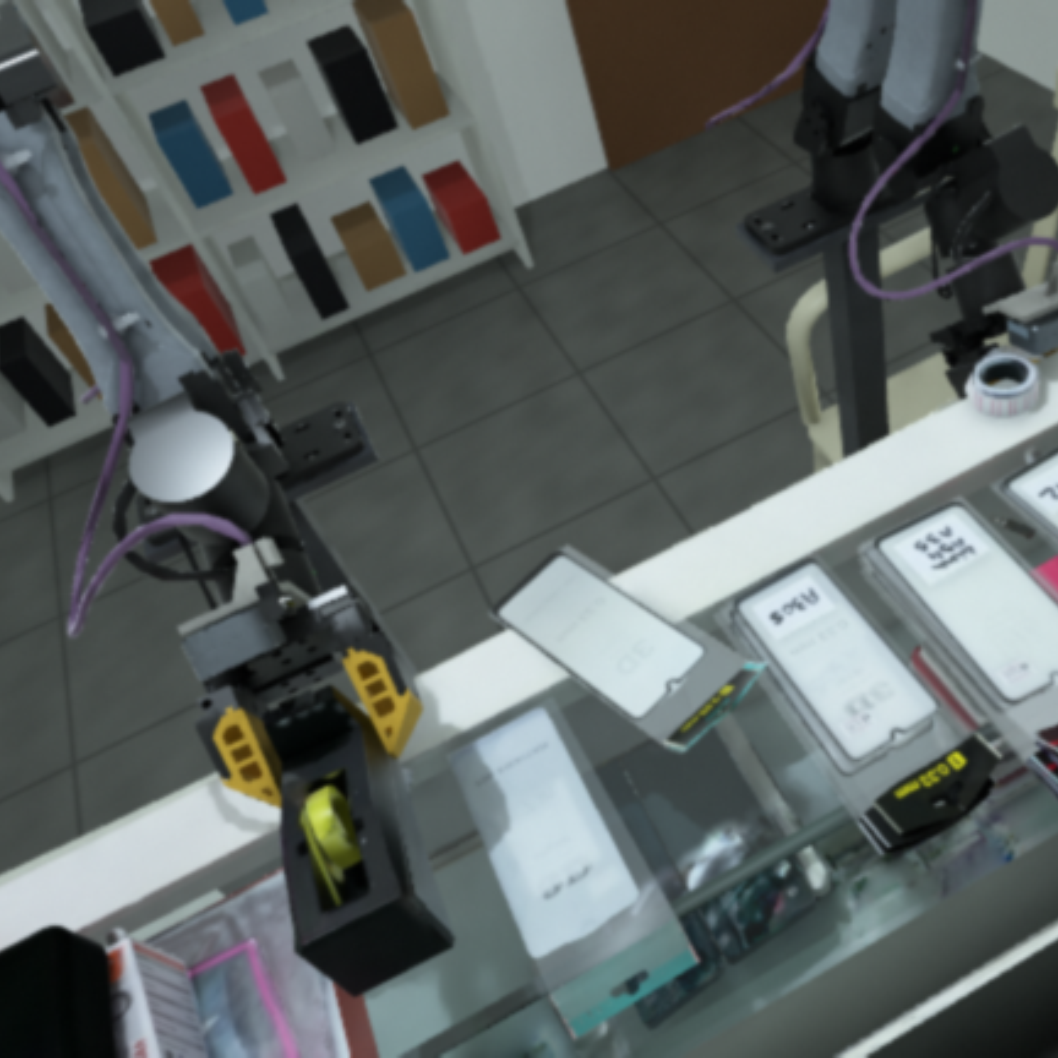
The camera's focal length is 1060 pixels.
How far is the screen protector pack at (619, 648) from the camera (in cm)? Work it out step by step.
Real span ≈ 7.7 cm
Opposite edges: (590, 689), (650, 605)
Span in the image = sqrt((650 - 590)^2 + (689 - 605)^2) = 103 px
Depth = focal length * real span / span in the image = 1060 * 7.7 / 103 = 79.2 cm
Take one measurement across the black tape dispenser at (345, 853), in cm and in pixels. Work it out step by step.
Real span ≈ 15.9 cm
Opposite edges: (296, 696), (386, 981)
Span in the image = sqrt((386 - 296)^2 + (981 - 696)^2) = 299 px
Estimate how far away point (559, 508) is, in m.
2.402
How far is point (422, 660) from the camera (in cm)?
219.5
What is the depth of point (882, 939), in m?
0.823
